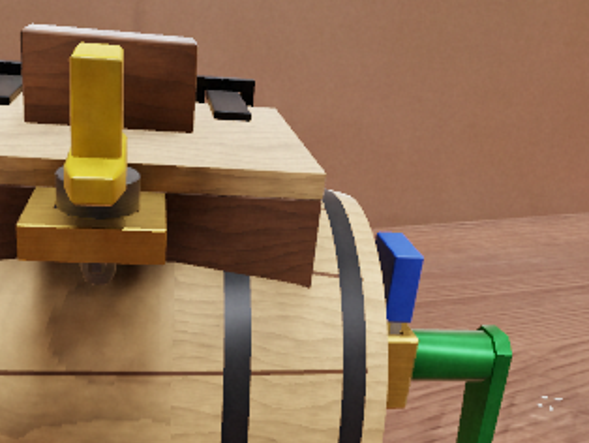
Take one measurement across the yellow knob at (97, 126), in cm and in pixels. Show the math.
Real size ≈ 3.6 cm
Endpoints: (97, 43), (97, 219)
Size in the image = 219 − 43 = 176 px
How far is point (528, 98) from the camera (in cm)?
75.2
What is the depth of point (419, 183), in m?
0.734
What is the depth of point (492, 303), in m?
0.587
